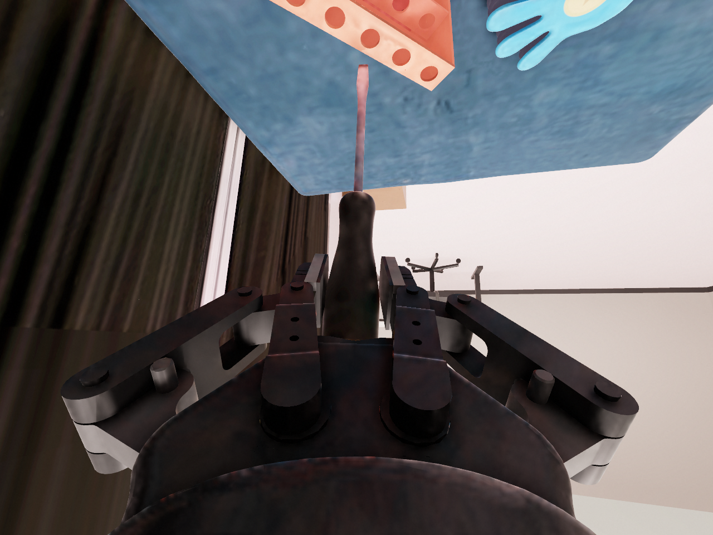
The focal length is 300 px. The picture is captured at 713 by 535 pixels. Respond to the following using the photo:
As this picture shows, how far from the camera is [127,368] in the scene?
72 mm

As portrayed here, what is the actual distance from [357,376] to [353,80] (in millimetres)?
367

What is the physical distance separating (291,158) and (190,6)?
23.5 cm

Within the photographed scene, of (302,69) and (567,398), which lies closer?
(567,398)

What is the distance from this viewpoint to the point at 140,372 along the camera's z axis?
7.2cm

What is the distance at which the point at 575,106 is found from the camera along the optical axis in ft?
1.232

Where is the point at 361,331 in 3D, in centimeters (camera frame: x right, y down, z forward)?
(0.2, 2.9, 13.6)

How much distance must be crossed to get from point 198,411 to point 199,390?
0.031 metres

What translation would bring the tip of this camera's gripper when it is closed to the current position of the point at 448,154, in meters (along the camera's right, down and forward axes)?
(0.147, -0.185, 0.320)

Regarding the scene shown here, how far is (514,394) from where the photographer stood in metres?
0.080

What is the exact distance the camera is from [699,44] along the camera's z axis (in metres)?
0.296

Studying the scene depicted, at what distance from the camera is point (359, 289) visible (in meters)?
0.141

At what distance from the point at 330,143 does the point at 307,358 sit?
0.446 meters

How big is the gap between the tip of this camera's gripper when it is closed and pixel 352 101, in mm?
310

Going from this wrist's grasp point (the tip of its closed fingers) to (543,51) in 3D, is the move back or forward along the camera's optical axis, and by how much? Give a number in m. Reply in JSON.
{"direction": "forward", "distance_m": 0.127}

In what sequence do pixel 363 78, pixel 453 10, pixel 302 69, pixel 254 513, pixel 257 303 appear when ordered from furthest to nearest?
pixel 302 69, pixel 453 10, pixel 363 78, pixel 257 303, pixel 254 513

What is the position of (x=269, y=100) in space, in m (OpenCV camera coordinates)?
(-0.111, -0.213, 0.381)

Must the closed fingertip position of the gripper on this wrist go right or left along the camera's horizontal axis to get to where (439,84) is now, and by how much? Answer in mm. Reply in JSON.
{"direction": "right", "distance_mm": 99}

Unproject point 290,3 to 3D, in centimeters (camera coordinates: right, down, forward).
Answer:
(-3.8, -15.4, 17.4)

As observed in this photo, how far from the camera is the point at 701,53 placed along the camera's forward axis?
0.304 m

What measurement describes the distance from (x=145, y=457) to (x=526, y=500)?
0.062m

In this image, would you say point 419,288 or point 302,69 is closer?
point 419,288

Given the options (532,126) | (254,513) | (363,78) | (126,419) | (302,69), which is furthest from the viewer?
(532,126)

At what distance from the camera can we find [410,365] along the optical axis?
6.6cm

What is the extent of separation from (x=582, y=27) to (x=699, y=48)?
0.152m

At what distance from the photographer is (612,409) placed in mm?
67
